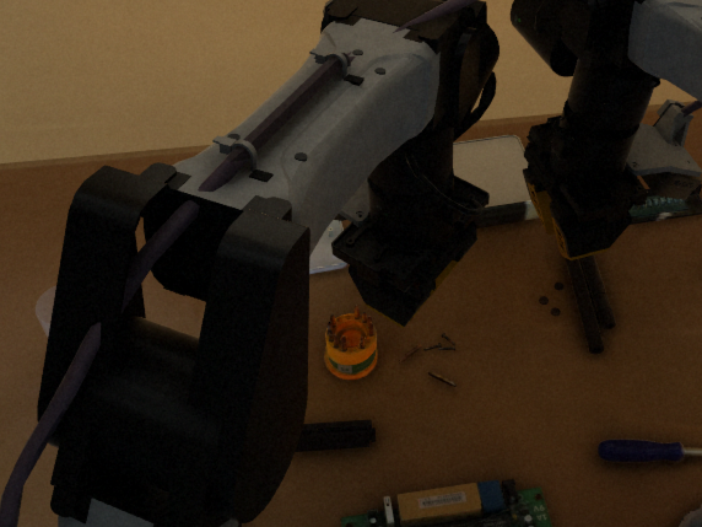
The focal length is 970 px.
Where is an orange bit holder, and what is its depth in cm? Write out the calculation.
Pixel: (333, 358)
Edge pixels: (351, 313), (351, 379)
Apparent size = 379 − 313 = 66 px
Real size ≈ 5.4 cm
Distance = focal length × real size ÷ apparent size = 970 × 5.4 ÷ 66 = 79.4 cm
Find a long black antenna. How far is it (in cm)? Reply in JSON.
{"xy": [576, 279], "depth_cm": 85.2}
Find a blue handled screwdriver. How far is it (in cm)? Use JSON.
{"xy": [642, 450], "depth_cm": 72.8}
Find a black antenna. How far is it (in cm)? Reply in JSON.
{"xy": [601, 304], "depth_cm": 83.1}
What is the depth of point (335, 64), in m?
0.451
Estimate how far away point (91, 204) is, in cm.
36.8
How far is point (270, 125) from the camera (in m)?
0.403
